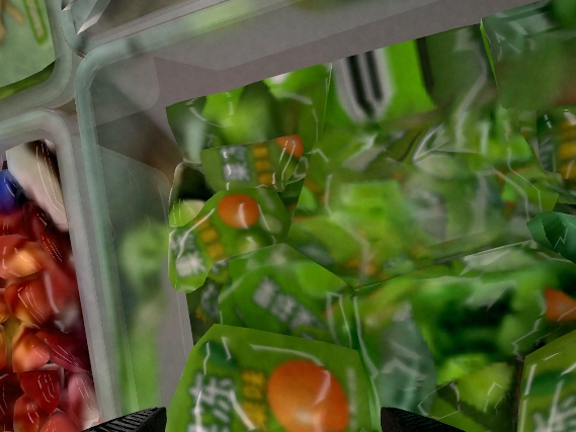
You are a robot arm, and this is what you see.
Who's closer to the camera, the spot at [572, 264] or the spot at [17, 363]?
spot at [572, 264]
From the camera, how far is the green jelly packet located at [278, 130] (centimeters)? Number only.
22.6
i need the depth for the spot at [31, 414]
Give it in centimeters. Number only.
21.0
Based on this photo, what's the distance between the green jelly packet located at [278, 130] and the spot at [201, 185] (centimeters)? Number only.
5.7
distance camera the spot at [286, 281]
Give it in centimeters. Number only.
20.7
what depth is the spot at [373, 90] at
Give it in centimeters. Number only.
20.6
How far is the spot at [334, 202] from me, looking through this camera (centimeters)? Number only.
22.0
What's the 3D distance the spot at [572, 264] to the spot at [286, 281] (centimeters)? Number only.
12.9
